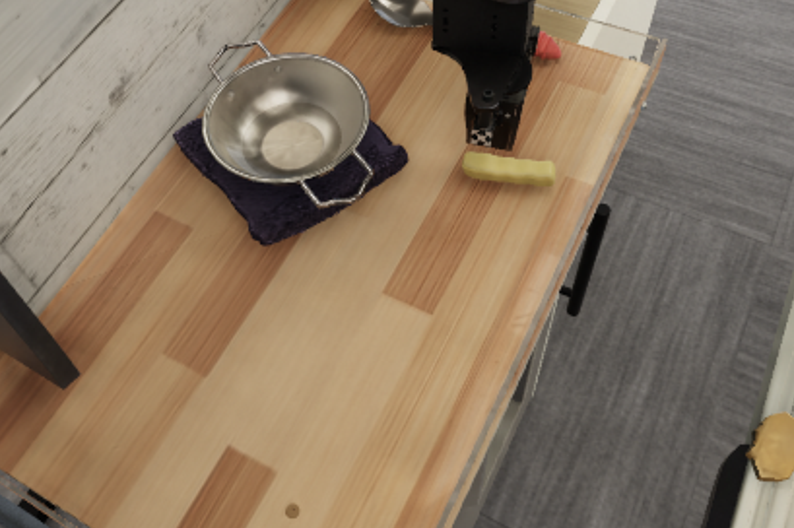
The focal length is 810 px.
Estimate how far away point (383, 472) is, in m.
0.39
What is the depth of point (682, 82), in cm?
127.7
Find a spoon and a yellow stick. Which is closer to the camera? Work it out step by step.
Spoon: at (400, 8), depth ≈ 57.6 cm
Yellow stick: at (505, 173), depth ≈ 47.5 cm
Depths: 47.5 < 57.6
Answer: yellow stick
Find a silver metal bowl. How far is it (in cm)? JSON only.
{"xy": [278, 131], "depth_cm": 51.0}
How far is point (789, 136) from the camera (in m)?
1.20
